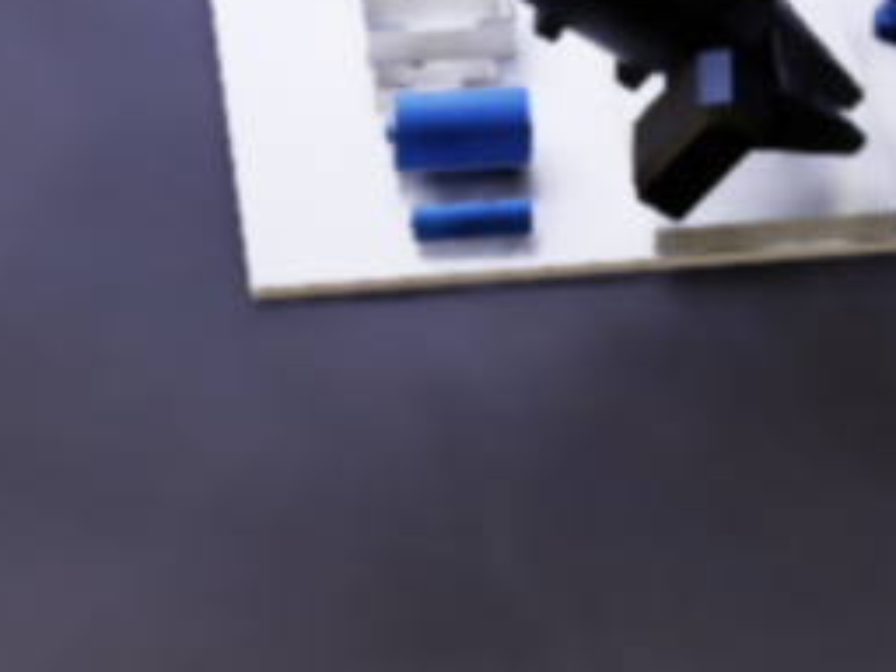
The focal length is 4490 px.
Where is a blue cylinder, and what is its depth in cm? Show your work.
Pixel: (460, 222)
Endpoints: (410, 225), (531, 215)
Span in the image = √((531 - 410)² + (225 - 215)²) = 121 px
True span ≈ 5.0 cm
Distance from the camera = focal length · true span / span in the image = 4490 · 5.0 / 121 = 185.5 cm
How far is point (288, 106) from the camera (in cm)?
193.1
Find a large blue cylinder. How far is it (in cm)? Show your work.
Pixel: (481, 138)
Endpoints: (385, 134), (531, 126)
Span in the image = √((531 - 385)² + (134 - 126)²) = 146 px
True span ≈ 6.2 cm
Distance from the camera = focal length · true span / span in the image = 4490 · 6.2 / 146 = 190.7 cm
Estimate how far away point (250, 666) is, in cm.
166.7
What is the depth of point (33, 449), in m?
1.758
